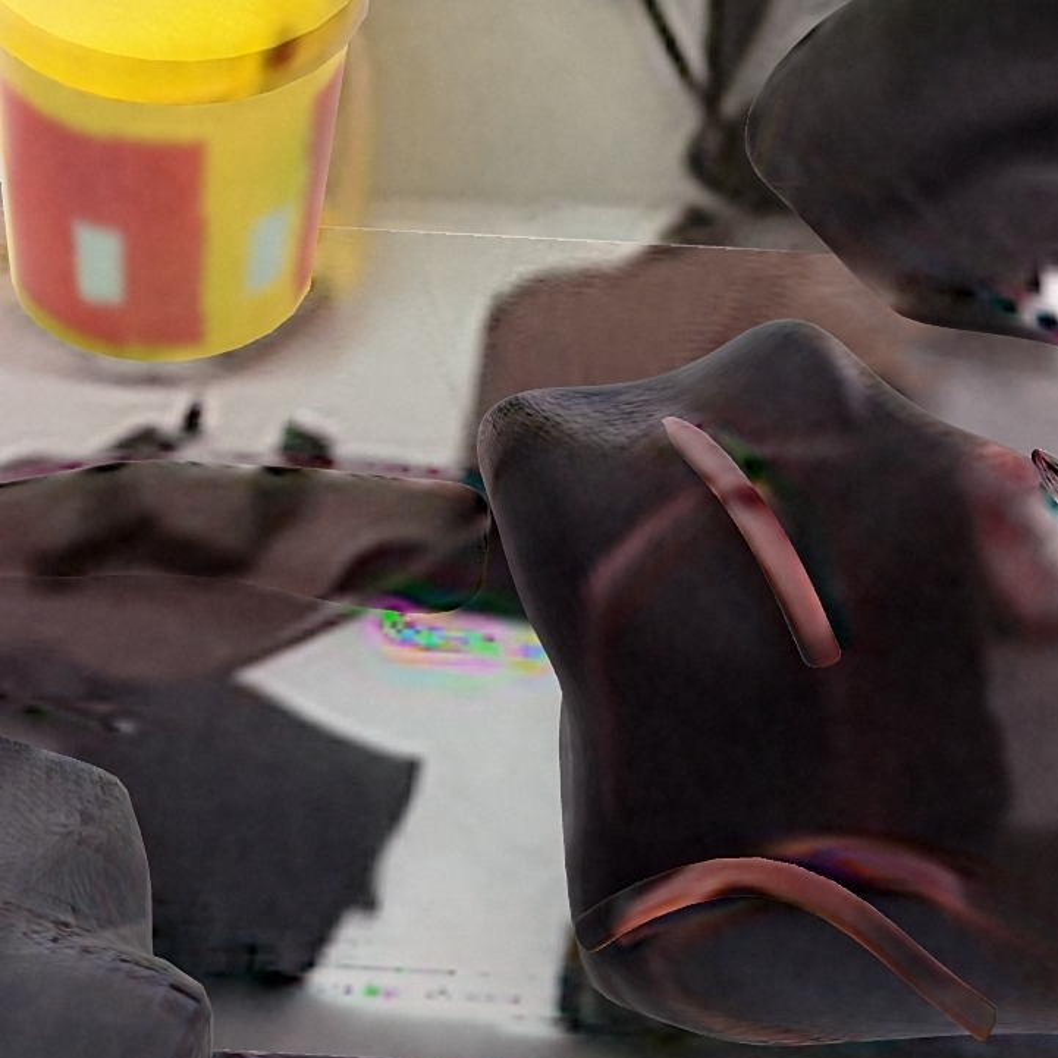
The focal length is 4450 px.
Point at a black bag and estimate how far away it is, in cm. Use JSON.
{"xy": [857, 708], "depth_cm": 104.1}
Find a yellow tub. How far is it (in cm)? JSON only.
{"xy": [173, 223], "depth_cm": 133.0}
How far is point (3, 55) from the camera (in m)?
1.316
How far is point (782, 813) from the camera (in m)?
1.049
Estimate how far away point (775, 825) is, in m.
1.050
